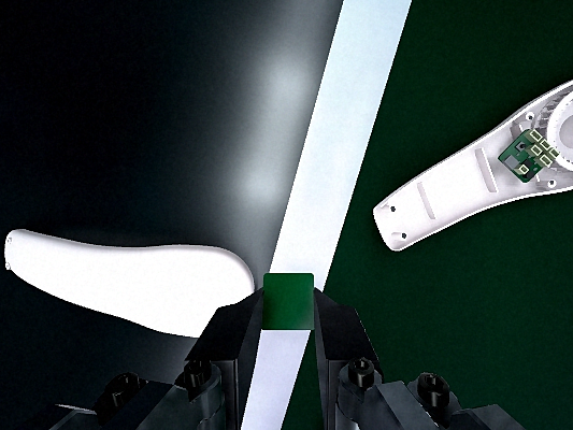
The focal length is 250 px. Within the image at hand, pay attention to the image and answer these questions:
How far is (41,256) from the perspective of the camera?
16.2cm

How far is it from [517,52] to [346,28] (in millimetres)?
111

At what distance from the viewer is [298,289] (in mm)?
110

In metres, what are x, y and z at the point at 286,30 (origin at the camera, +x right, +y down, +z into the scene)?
(0.001, -0.118, 0.159)

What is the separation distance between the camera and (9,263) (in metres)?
0.176

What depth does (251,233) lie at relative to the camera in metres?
0.177

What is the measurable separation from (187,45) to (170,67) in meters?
0.018

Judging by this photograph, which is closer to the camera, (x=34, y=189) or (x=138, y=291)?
(x=138, y=291)

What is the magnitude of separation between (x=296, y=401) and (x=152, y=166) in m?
0.206

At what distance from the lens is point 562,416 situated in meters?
0.182

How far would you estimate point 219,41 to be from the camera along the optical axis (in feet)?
0.532

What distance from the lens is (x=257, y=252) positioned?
0.179 meters

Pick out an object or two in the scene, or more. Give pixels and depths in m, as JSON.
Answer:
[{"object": "green circuit module", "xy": [283, 312], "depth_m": 0.105}, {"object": "white housing shell", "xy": [84, 276], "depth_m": 0.156}]

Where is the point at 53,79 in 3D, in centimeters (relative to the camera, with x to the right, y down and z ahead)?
(-15.4, -9.0, 17.1)

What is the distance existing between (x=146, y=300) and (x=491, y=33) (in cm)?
27.6

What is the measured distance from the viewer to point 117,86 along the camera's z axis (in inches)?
6.67
